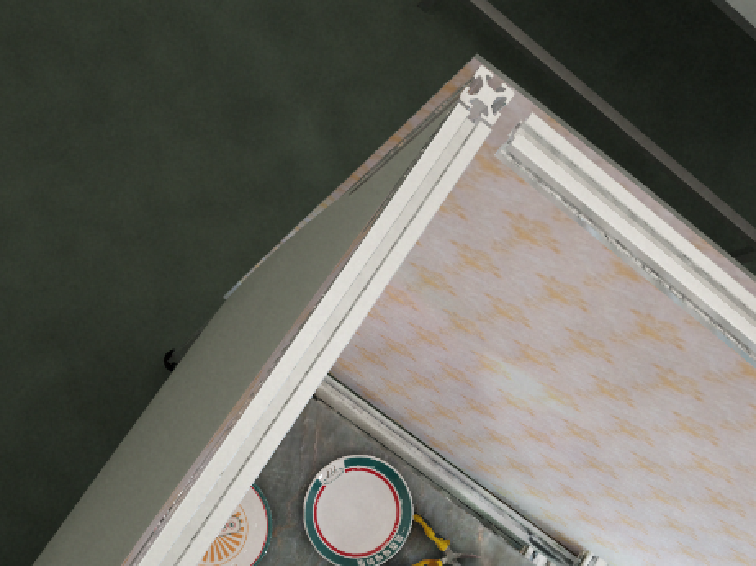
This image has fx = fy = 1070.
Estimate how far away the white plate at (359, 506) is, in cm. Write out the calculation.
Real size ≈ 17.8 cm
Edge pixels: (303, 512), (411, 512)
Size in pixels = 411 - 303 = 108 px
Distance = focal length · real size / size in pixels = 1070 · 17.8 / 108 = 176.4 cm
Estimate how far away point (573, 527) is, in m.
1.765
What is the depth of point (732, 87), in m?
2.926
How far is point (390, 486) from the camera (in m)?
1.725
